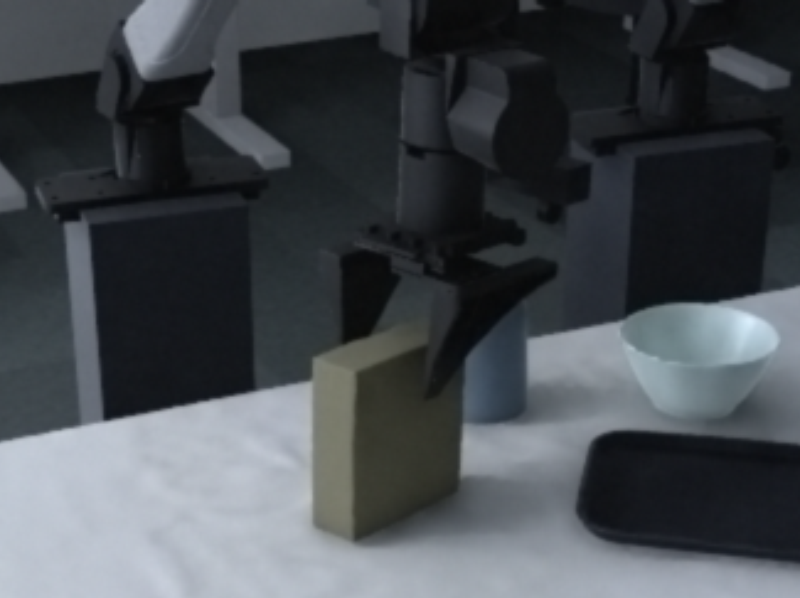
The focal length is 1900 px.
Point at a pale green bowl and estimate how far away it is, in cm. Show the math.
Location: (663, 348)
Edge pixels: (630, 361), (769, 361)
Size in the image = 769 - 630 = 139 px
Physical size ≈ 9.9 cm
Distance from the camera = focal length × physical size / size in the image = 1900 × 9.9 / 139 = 135.3 cm
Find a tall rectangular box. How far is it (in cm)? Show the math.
Location: (368, 486)
Edge pixels: (388, 329), (388, 526)
Size in the image = 526 - 329 = 197 px
Physical size ≈ 13.3 cm
Distance from the camera = focal length × physical size / size in the image = 1900 × 13.3 / 197 = 128.3 cm
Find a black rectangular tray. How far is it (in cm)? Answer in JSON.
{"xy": [621, 488], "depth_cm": 131.6}
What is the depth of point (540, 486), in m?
1.329
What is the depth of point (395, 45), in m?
1.181
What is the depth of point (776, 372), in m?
1.478
